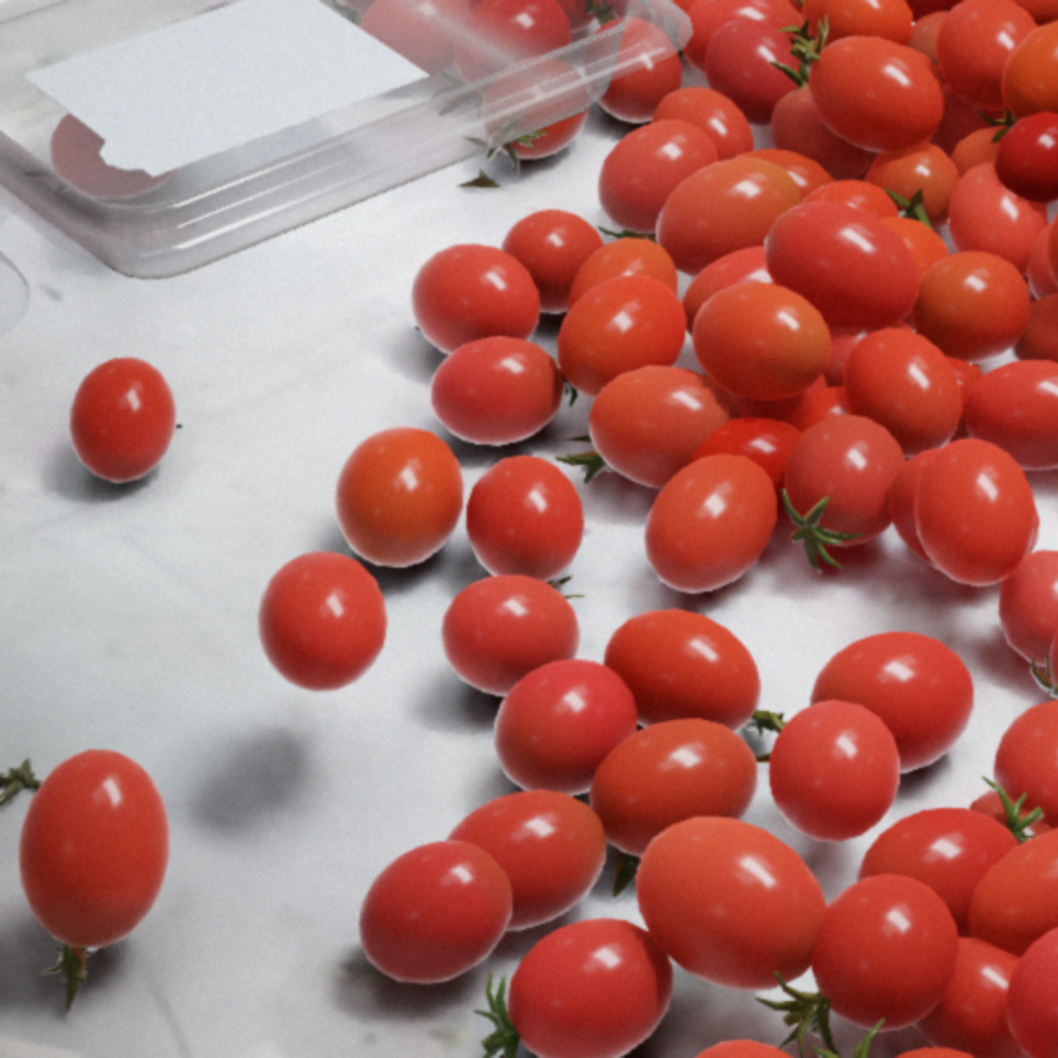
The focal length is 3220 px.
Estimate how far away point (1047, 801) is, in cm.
57.7
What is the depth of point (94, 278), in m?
0.755
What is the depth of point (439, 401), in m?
0.691
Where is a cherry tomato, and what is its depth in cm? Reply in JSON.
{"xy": [105, 403], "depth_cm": 68.0}
